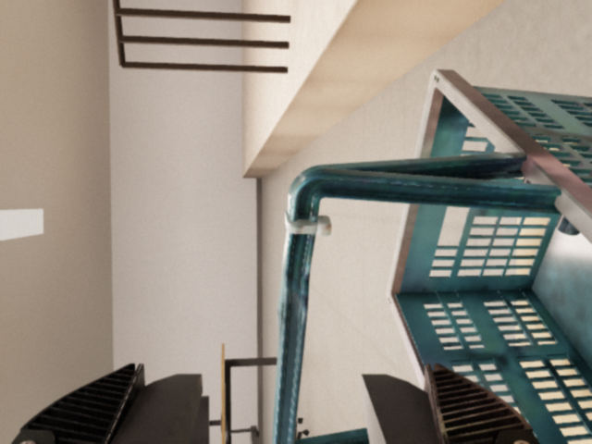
Camera distance of the blue basket near (488, 193)?
Around 22.4 cm.
i need the depth for point (464, 177)
Close to 24.4 cm.
i need the depth for point (350, 176)
Roughly 21.7 cm from the viewpoint.
between point (450, 413) and point (502, 243) which is further from camera
Point (502, 243) is further.
